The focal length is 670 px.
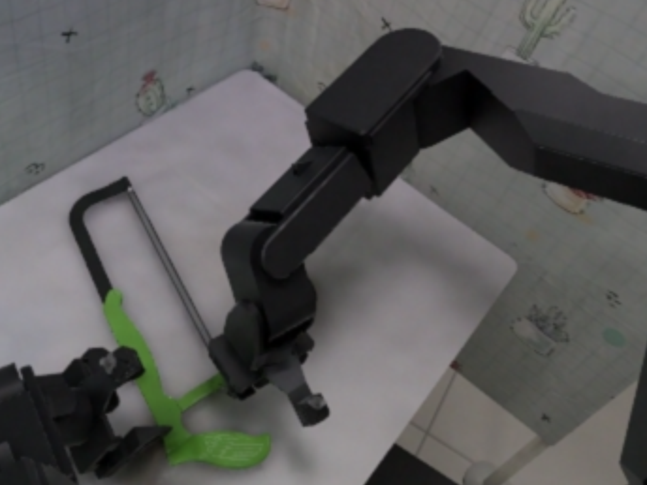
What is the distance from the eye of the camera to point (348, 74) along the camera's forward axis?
0.70 metres

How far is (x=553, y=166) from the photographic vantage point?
2.121 ft

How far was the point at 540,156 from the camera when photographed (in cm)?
64.7

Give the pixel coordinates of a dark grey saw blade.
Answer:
[202, 328]

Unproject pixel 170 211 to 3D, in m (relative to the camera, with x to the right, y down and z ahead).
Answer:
(-0.222, -0.046, 0.977)

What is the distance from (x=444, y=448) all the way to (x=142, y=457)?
3.521 ft

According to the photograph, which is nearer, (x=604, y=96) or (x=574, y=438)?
(x=604, y=96)

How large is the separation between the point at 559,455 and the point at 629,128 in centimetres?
134.3

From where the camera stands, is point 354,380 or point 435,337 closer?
point 354,380

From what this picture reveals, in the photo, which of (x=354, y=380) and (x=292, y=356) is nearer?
(x=292, y=356)

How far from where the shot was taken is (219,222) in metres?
0.98

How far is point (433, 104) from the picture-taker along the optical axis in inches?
28.09

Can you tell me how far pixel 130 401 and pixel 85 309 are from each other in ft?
0.45

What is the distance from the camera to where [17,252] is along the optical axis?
878mm

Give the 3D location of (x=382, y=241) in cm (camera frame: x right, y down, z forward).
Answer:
(9.2, -0.2, 103.8)

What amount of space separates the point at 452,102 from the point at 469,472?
45.91 inches

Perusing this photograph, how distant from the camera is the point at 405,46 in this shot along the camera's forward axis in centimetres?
71.1

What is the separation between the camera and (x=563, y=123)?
625 mm
